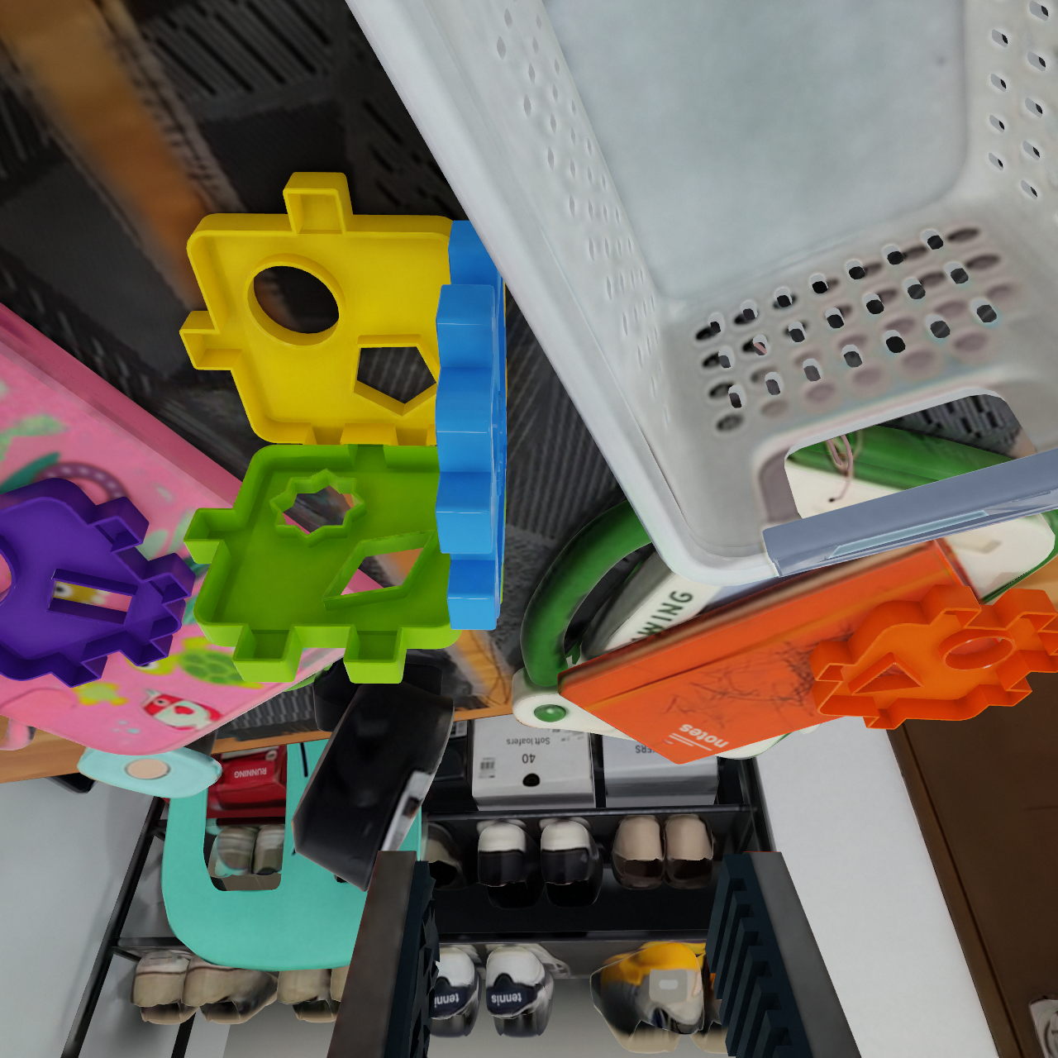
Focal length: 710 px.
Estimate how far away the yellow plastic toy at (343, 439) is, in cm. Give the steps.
True size ≈ 16.5 cm
Edge pixels: (343, 173), (343, 662)
Size in pixels = 662 - 173 = 489 px
Depth = focal length · true size / size in pixels = 710 · 16.5 / 489 = 24.0 cm
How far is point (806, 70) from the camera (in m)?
0.21
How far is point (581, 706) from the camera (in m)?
0.42
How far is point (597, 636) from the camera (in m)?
0.40
